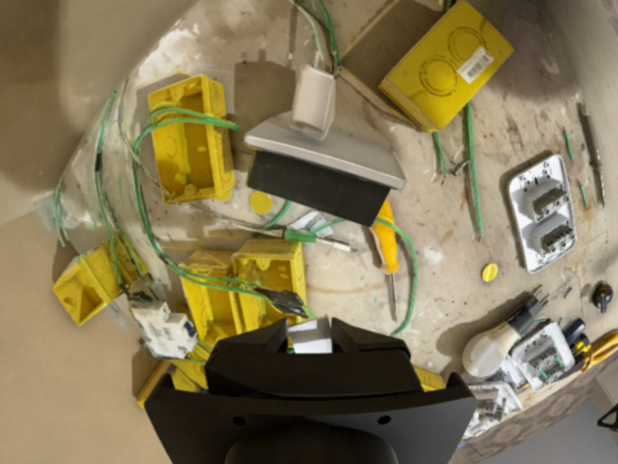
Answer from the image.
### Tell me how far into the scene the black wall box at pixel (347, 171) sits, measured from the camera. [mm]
~175mm

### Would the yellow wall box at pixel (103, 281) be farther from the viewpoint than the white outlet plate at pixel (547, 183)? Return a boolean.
true

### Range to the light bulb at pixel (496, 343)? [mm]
~257mm

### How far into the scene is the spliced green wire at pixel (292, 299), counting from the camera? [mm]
~233mm

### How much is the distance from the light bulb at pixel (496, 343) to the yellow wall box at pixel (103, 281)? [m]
~0.438m

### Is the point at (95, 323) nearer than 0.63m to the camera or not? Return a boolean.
true

